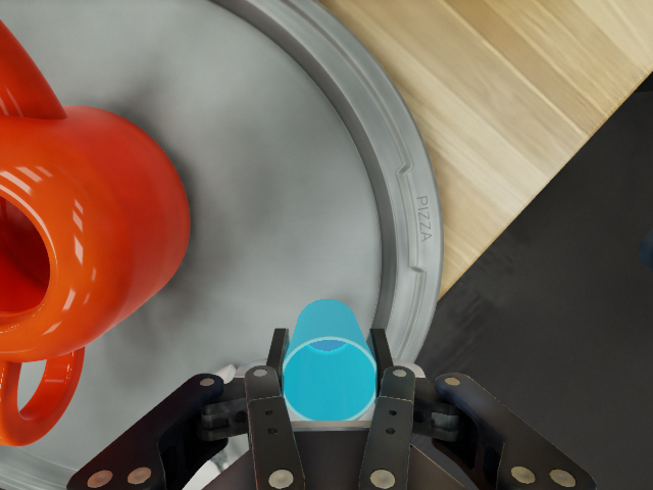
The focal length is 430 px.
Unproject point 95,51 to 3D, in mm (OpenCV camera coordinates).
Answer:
(-114, -96, 212)

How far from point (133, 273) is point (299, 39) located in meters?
0.130

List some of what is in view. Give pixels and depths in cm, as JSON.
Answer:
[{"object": "blue plastic cup", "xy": [325, 384], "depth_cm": 20.5}]

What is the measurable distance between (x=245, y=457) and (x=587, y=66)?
0.770ft

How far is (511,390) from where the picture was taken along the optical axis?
43.57 inches

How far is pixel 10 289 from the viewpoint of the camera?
215 mm

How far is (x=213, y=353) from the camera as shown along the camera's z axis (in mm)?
255

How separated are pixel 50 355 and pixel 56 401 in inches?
2.03

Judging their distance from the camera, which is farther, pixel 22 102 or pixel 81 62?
pixel 81 62

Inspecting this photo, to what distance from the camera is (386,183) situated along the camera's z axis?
22.1 cm

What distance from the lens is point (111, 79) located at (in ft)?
0.705

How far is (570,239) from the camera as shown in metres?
1.000

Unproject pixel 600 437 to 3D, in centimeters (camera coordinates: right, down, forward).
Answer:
(73.2, 51.4, 114.4)

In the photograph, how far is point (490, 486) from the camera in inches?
5.30

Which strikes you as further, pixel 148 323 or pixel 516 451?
pixel 148 323

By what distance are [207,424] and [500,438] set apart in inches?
3.91

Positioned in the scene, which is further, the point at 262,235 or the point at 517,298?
the point at 517,298

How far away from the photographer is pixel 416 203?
0.221 m
